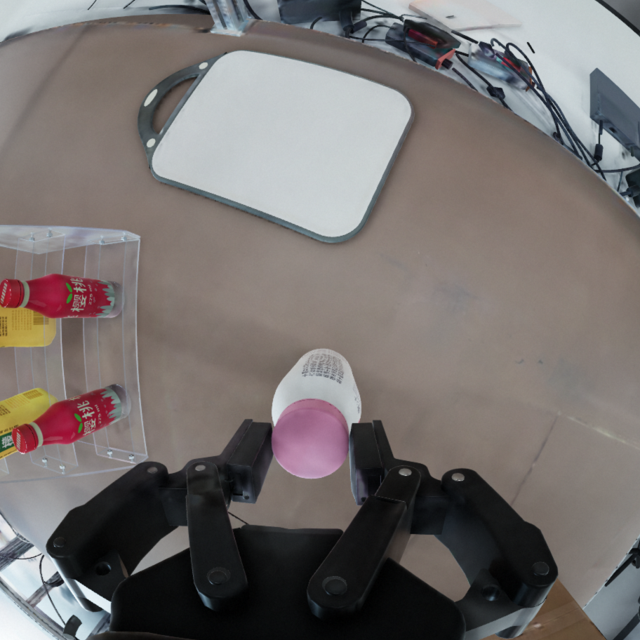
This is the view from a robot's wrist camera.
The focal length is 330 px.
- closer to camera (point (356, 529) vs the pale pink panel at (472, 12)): point (356, 529)
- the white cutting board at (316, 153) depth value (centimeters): 37
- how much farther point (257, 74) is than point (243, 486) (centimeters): 25
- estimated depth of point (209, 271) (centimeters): 39
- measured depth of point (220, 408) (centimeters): 39
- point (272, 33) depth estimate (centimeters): 37
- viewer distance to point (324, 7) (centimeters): 35
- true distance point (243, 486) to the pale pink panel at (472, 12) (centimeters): 75
